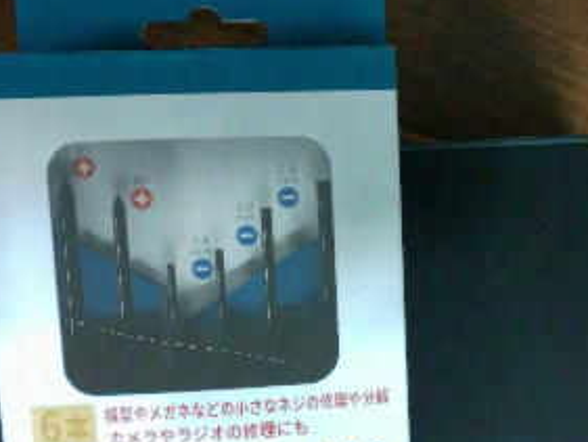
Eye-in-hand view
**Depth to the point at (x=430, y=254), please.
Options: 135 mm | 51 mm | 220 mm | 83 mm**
135 mm

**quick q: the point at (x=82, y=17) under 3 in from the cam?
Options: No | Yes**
No

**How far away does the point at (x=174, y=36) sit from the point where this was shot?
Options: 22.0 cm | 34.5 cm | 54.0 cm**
22.0 cm

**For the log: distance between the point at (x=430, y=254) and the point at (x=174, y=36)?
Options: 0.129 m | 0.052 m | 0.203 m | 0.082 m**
0.129 m

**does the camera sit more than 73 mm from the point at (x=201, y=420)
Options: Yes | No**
Yes

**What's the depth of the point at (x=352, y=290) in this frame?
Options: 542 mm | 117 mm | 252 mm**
117 mm

